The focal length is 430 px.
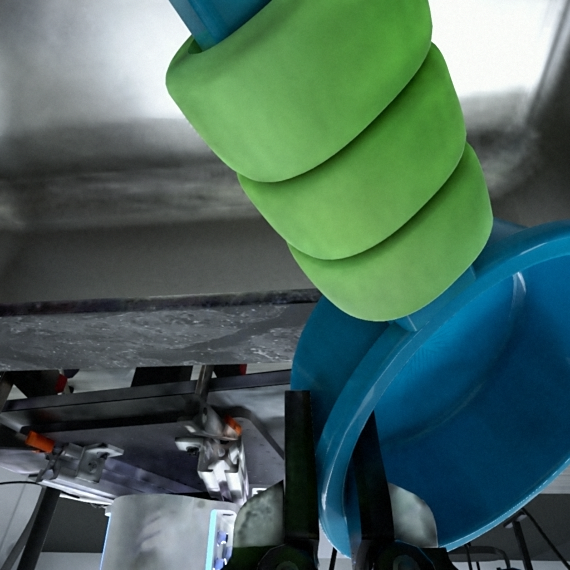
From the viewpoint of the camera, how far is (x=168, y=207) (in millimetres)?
408

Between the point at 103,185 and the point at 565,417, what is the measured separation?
1.319ft

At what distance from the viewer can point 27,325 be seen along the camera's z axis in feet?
1.12

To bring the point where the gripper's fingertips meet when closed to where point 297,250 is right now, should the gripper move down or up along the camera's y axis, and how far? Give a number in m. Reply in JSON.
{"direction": "up", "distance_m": 0.043}

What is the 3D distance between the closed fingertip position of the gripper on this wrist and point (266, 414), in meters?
0.38

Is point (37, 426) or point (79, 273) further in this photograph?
point (37, 426)

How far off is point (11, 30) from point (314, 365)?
345 millimetres

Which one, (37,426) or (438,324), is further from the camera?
(37,426)

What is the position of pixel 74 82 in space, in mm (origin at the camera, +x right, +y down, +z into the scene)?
(-166, -160, 335)

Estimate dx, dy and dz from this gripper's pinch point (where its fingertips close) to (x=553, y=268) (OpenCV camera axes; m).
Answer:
(0.079, -0.042, 0.022)

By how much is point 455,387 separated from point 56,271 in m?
0.34

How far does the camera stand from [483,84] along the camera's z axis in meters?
0.33

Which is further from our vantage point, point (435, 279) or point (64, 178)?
point (64, 178)

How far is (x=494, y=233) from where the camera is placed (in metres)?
0.11

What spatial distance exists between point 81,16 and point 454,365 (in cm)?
33.1

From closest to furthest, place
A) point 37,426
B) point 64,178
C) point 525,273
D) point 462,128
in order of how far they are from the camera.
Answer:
point 462,128, point 525,273, point 64,178, point 37,426

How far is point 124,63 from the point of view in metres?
0.32

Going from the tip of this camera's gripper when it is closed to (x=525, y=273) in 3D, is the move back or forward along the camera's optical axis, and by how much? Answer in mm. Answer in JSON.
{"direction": "forward", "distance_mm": 36}

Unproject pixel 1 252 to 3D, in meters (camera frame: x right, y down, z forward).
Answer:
(-0.262, -0.030, 0.395)

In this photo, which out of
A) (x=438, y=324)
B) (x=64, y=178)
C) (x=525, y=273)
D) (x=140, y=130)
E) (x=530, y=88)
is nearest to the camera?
(x=438, y=324)

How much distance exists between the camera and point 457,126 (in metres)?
0.06

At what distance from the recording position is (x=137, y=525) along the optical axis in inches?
19.44

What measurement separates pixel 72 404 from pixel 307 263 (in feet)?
1.61

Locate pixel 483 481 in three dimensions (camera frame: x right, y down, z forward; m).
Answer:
(0.075, 0.074, 0.161)

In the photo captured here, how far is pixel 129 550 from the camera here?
48.2 cm

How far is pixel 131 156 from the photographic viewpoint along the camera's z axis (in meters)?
0.39

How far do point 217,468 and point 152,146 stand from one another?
0.36 m
